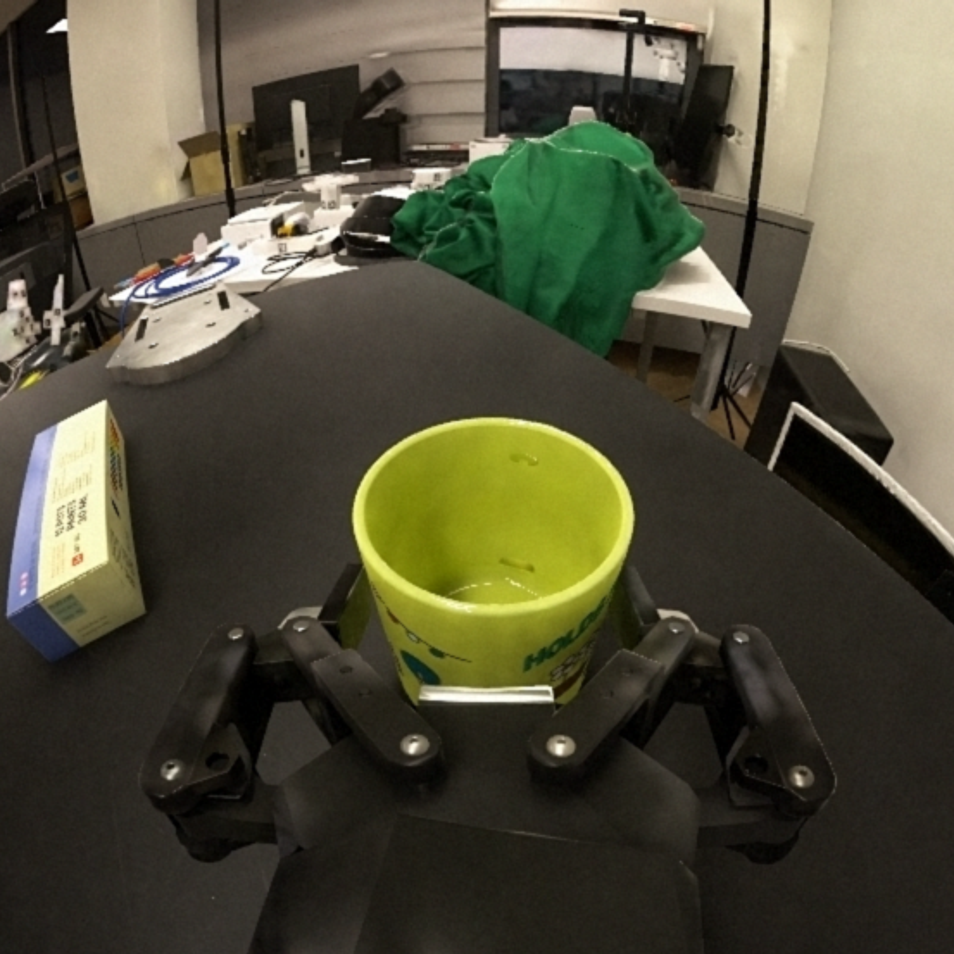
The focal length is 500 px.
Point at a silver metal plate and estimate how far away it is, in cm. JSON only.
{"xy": [185, 332], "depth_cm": 45.1}
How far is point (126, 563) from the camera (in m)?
0.220
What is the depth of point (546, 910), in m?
0.041
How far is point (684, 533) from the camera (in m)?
0.269
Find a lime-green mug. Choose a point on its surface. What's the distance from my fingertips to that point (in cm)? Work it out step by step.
Where the fingertips would meet: pixel (489, 572), depth ≈ 18.2 cm
Lime-green mug: pixel (483, 566), depth ≈ 23.2 cm
Ahead = object depth - fingertip depth = 23.2 - 18.2 = 5.0 cm
Right of the fingertips ≈ -0.3 cm
Down from the fingertips ≈ 0.5 cm
Distance = sqrt(ahead^2 + right^2 + down^2) = sqrt(5.0^2 + (-0.3)^2 + 0.5^2) = 5.0 cm
